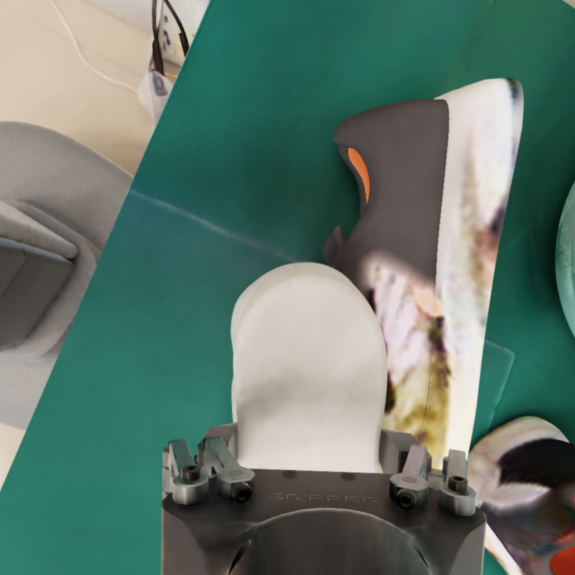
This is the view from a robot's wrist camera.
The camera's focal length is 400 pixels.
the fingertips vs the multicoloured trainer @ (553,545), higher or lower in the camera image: Higher.
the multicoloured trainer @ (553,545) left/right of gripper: Right.
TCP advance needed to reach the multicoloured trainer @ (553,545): 0.047 metres.
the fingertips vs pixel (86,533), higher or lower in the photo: Higher.
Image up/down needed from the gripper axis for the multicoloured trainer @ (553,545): Down.
